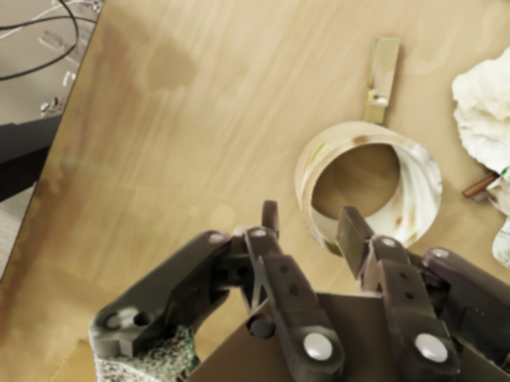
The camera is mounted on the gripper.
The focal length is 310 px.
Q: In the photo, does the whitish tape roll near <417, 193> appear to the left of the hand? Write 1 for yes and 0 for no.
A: 0
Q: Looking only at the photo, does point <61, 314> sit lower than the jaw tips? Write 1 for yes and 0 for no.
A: 1
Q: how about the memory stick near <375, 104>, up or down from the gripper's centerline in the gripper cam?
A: Up
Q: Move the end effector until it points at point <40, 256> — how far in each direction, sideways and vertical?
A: 8.8 in to the left, 3.2 in down
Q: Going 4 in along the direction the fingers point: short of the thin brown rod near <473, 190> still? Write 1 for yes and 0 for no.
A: 0
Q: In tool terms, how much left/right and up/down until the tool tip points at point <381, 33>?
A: 2.2 in to the right, 3.9 in up
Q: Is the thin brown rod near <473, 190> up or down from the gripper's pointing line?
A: Down
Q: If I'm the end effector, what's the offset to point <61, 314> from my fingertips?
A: 8.6 in to the left, 5.8 in down, 3.2 in forward
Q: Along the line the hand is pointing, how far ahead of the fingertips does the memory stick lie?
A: 2.9 in
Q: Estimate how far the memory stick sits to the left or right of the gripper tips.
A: 2.2 in to the right
